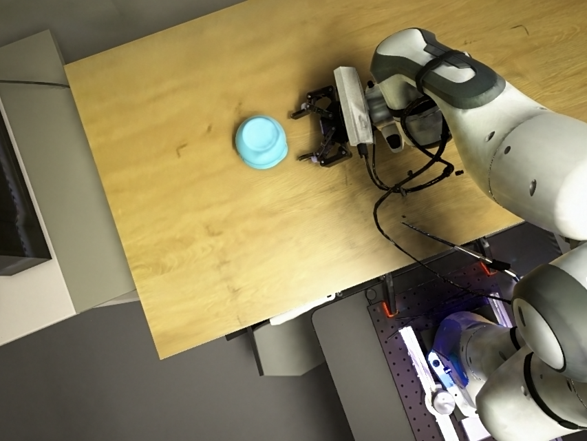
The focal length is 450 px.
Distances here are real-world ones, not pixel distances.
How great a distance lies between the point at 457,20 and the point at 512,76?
0.167 meters

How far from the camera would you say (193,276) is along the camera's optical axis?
90.4 cm

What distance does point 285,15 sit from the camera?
97.6cm

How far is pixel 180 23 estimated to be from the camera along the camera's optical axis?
154.0 cm

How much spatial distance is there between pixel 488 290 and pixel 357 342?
12.85 inches

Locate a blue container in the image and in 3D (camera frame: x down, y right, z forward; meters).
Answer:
(250, 138), at (-0.155, -0.081, 0.863)

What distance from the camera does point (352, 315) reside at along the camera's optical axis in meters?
1.061

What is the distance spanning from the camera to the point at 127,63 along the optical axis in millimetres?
958

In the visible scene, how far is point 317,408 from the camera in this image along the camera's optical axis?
175.2 centimetres

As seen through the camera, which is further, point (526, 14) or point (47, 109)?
point (47, 109)

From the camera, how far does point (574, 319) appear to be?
0.372m

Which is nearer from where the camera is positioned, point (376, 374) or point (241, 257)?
point (241, 257)

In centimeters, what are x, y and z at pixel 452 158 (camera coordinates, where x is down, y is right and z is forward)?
(-12.7, 32.7, 94.1)

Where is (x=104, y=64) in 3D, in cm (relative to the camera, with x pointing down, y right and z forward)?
(-33.2, -40.3, 95.7)

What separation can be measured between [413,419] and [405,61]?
0.787 metres

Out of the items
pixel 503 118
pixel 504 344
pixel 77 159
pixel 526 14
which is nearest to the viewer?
pixel 503 118

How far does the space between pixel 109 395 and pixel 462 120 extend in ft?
5.631

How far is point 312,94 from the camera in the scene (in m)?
0.882
